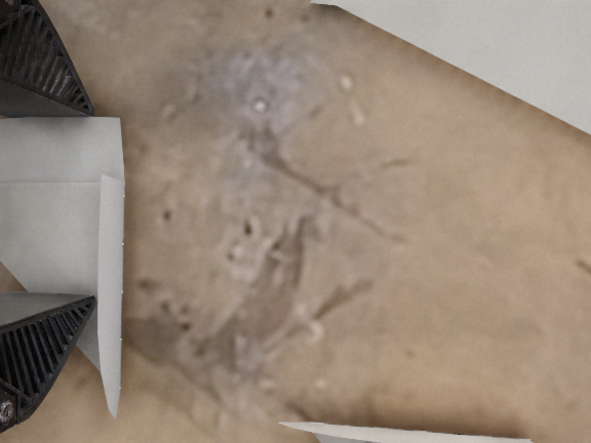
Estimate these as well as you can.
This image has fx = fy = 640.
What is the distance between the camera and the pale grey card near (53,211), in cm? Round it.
19

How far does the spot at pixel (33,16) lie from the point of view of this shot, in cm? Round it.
16

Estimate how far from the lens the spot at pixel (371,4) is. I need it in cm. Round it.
19

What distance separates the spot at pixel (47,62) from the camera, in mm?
165

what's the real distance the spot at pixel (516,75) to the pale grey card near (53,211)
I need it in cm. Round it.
14

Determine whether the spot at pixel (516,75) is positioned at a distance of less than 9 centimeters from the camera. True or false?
False.

